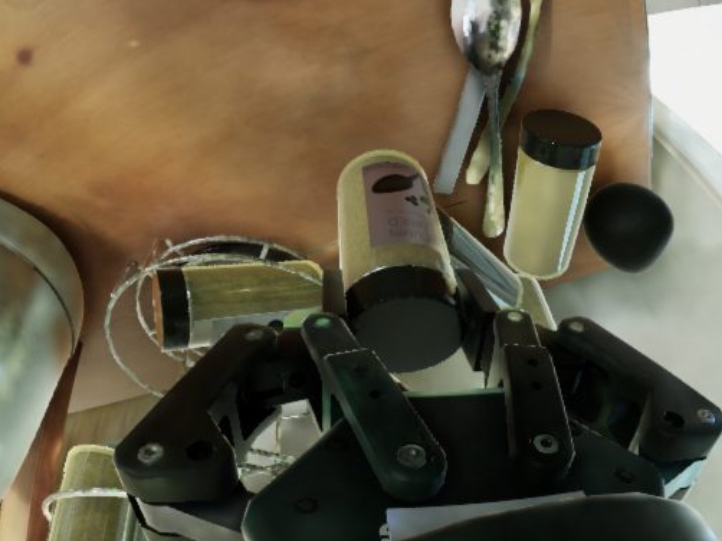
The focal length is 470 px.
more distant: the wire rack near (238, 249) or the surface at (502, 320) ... the wire rack near (238, 249)
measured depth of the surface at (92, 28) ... 7.1in
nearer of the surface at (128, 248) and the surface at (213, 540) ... the surface at (213, 540)
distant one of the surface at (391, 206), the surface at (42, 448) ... the surface at (42, 448)
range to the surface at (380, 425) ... 3.2in
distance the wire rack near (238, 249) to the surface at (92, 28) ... 6.2in
